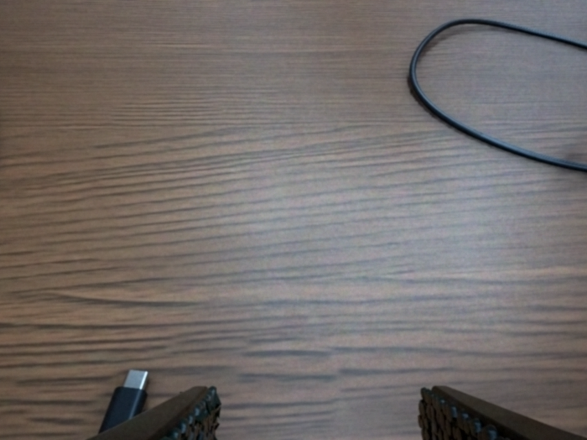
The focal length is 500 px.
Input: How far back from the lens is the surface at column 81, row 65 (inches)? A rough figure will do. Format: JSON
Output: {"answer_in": 14}
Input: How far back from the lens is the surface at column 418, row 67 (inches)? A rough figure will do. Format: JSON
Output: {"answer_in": 15}
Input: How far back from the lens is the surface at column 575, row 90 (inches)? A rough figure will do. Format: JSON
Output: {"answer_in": 14}
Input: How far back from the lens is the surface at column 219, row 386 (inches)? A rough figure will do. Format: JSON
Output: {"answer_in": 7}
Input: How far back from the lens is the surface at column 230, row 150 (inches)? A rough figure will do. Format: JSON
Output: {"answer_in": 11}
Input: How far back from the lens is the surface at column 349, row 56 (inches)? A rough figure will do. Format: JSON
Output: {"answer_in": 15}
